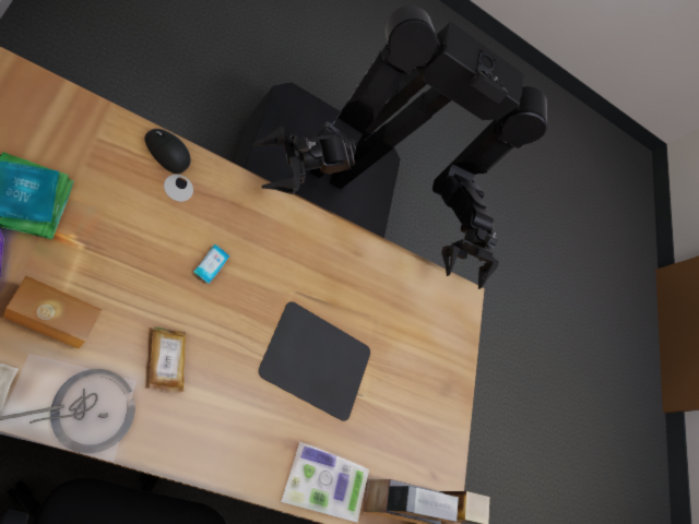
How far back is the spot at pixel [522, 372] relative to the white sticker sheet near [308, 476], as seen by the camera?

~1.53m

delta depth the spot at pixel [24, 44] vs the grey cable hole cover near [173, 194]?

~0.70m

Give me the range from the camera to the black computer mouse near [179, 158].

~1.41m

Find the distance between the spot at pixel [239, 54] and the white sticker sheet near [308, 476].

~1.87m

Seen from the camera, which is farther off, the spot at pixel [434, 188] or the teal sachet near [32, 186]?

The spot at pixel [434, 188]

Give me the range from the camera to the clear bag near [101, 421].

~1.19m

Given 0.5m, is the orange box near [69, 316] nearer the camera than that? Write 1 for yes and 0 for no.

0

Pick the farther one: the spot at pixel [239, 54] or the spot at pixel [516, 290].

The spot at pixel [516, 290]

